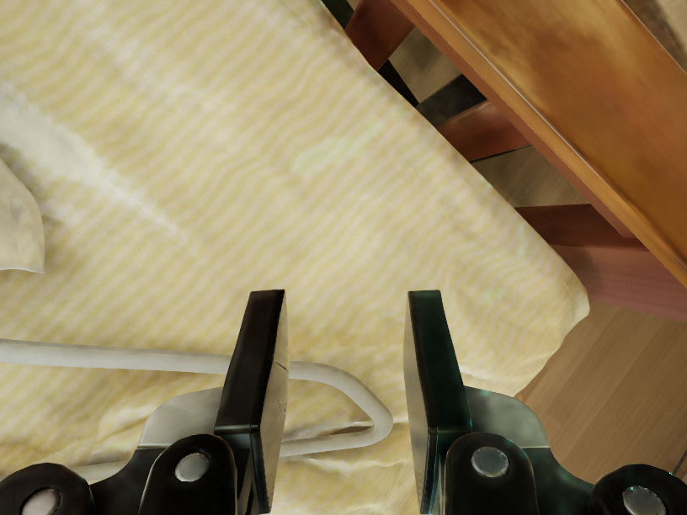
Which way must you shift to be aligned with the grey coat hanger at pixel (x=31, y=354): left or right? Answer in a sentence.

Relative to the gripper, the grey coat hanger at pixel (x=31, y=354) is on the left.

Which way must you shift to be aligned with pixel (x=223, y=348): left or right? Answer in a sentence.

Relative to the gripper, pixel (x=223, y=348) is on the left.

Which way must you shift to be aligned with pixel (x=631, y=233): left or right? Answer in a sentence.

Relative to the gripper, pixel (x=631, y=233) is on the right.

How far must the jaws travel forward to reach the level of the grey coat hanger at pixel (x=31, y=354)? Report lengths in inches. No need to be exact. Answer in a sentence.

In the gripper's forward direction, the gap from the tips to the grey coat hanger at pixel (x=31, y=354) measures 3 in.

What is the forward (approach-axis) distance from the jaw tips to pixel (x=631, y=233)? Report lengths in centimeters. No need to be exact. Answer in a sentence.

To be level with pixel (x=631, y=233), the gripper must still advance 18 cm.

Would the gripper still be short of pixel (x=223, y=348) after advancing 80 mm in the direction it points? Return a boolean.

true

